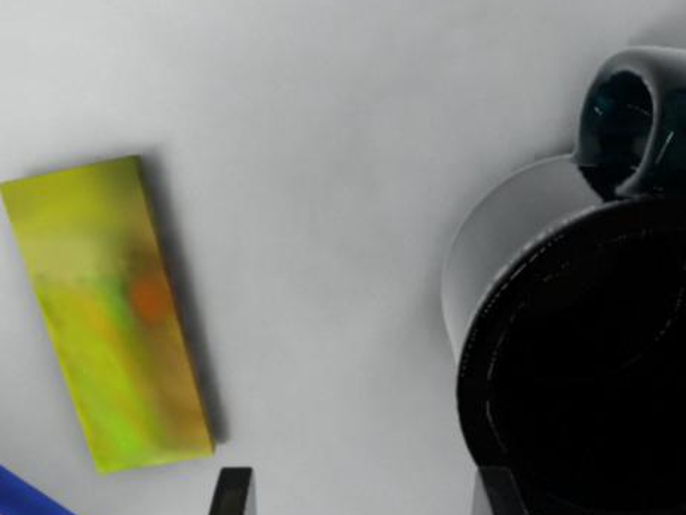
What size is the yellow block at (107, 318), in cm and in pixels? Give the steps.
Actual size ≈ 12.4 cm
Edge pixels: (68, 168), (146, 465)
Apparent size = √((146 - 68)² + (465 - 168)²) = 307 px
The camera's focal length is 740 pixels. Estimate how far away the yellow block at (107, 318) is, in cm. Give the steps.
Depth = focal length × actual size / apparent size = 740 × 12.4 / 307 = 29.9 cm
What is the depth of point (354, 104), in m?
0.261
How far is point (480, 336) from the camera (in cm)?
19.5
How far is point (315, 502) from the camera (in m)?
0.331
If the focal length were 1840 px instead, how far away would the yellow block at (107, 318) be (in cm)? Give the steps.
Depth = focal length × actual size / apparent size = 1840 × 12.4 / 307 = 74.3 cm
